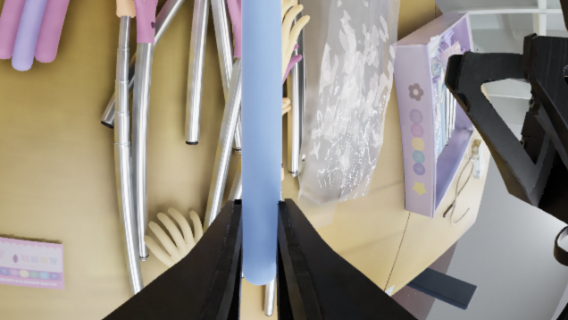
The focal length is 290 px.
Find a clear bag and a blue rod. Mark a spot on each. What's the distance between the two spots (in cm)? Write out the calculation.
Clear bag: at (325, 117), depth: about 23.0 cm
Blue rod: at (267, 105), depth: about 8.4 cm
Gap across the image: about 5.9 cm
Depth gap = 23.0 - 8.4 = 14.6 cm
Distance = sqrt(gap across the image^2 + depth gap^2) = sqrt(5.9^2 + 14.6^2) = 15.7 cm
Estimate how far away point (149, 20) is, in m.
0.143
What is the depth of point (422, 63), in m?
0.293
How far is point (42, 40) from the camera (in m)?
0.118
